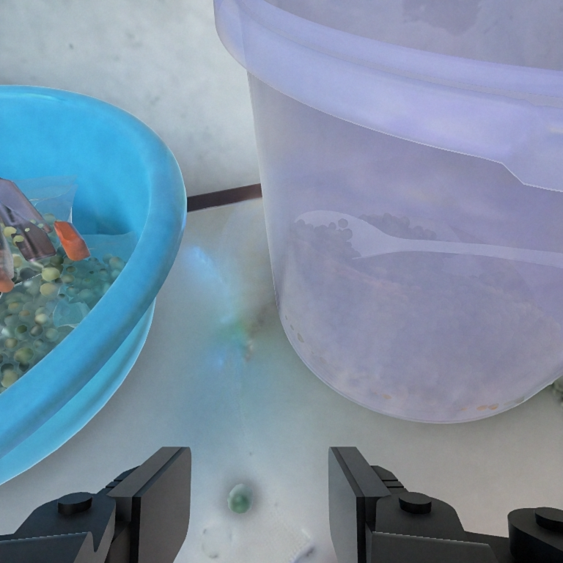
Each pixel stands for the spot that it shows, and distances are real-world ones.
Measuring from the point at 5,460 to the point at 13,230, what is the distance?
111mm

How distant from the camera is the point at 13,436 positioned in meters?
0.116

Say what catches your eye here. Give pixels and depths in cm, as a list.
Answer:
- single green pea (235, 503): 17.8 cm
- grey orange utensil (18, 202): 22.4 cm

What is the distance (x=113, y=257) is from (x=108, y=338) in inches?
3.91

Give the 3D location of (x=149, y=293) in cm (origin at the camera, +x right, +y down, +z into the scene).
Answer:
(-4.8, 0.4, 14.6)

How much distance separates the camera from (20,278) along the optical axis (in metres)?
0.210

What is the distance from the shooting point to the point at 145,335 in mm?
210

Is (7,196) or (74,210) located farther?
(74,210)

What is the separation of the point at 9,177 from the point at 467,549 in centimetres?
31.8

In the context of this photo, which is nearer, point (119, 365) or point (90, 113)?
point (119, 365)

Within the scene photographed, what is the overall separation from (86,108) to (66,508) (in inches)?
8.89

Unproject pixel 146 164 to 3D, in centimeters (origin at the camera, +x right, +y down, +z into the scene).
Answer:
(-6.5, -5.6, 19.5)

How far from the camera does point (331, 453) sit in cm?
10.1

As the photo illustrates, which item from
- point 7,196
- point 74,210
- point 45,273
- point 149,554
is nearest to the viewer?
point 149,554

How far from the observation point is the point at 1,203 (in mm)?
218

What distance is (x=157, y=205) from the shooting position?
0.562 ft

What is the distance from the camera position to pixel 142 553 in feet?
0.234

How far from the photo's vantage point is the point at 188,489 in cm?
10.4
